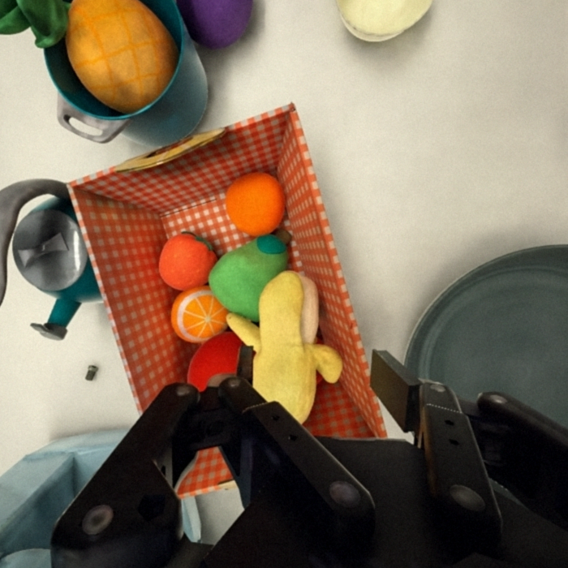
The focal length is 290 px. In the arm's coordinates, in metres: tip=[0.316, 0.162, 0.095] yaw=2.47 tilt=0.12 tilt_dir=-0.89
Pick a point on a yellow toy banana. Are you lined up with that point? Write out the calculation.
Yellow toy banana: at (284, 338)
Going straight down, the gripper lands at: (304, 332)
Error right in the image ≈ -0.014 m
Error up in the image ≈ -0.001 m
Image right, in the arm's axes = (cos(yaw), sin(yaw)) = (cos(2.47), sin(2.47)) = (-0.783, 0.622)
Image up, in the arm's axes = (-sin(yaw), cos(yaw)) = (-0.622, -0.783)
Move = error right × image right + error up × image up = -0.014 × (-0.783, 0.622) + (-0.001) × (-0.622, -0.783) = (0.012, -0.008) m
Goal = tip + move = (0.316, 0.162) + (0.012, -0.008) = (0.328, 0.154) m
Distance to move = √(0.012² + (-0.008)²) = 0.014 m
Lined up (within 0.02 m)? 0.014 < 0.02, so yes
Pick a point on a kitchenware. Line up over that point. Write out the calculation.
Kitchenware: at (59, 251)
Going straight down, the gripper lands at: (304, 332)
Error right in the image ≈ -0.208 m
Error up in the image ≈ 0.050 m
Image right, in the arm's axes = (cos(yaw), sin(yaw)) = (cos(2.47), sin(2.47)) = (-0.783, 0.622)
Image up, in the arm's axes = (-sin(yaw), cos(yaw)) = (-0.622, -0.783)
Move = error right × image right + error up × image up = -0.208 × (-0.783, 0.622) + 0.050 × (-0.622, -0.783) = (0.132, -0.169) m
Goal = tip + move = (0.316, 0.162) + (0.132, -0.169) = (0.448, -0.007) m
Distance to move = √(0.132² + (-0.169)²) = 0.214 m
Already lined up (within 0.02 m)? 0.214 ≥ 0.02, so no
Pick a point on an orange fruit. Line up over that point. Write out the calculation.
Orange fruit: at (245, 202)
Going straight down, the gripper lands at: (304, 332)
Error right in the image ≈ -0.053 m
Error up in the image ≈ 0.097 m
Image right, in the arm's axes = (cos(yaw), sin(yaw)) = (cos(2.47), sin(2.47)) = (-0.783, 0.622)
Image up, in the arm's axes = (-sin(yaw), cos(yaw)) = (-0.622, -0.783)
Move = error right × image right + error up × image up = -0.053 × (-0.783, 0.622) + 0.097 × (-0.622, -0.783) = (-0.019, -0.109) m
Goal = tip + move = (0.316, 0.162) + (-0.019, -0.109) = (0.297, 0.053) m
Distance to move = √((-0.019)² + (-0.109)²) = 0.111 m
Already lined up (within 0.02 m)? 0.111 ≥ 0.02, so no
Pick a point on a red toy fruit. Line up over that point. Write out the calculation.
Red toy fruit: at (179, 268)
Going straight down, the gripper lands at: (304, 332)
Error right in the image ≈ -0.108 m
Error up in the image ≈ 0.038 m
Image right, in the arm's axes = (cos(yaw), sin(yaw)) = (cos(2.47), sin(2.47)) = (-0.783, 0.622)
Image up, in the arm's axes = (-sin(yaw), cos(yaw)) = (-0.622, -0.783)
Move = error right × image right + error up × image up = -0.108 × (-0.783, 0.622) + 0.038 × (-0.622, -0.783) = (0.061, -0.097) m
Goal = tip + move = (0.316, 0.162) + (0.061, -0.097) = (0.377, 0.065) m
Distance to move = √(0.061² + (-0.097)²) = 0.115 m
Already lined up (within 0.02 m)? 0.115 ≥ 0.02, so no
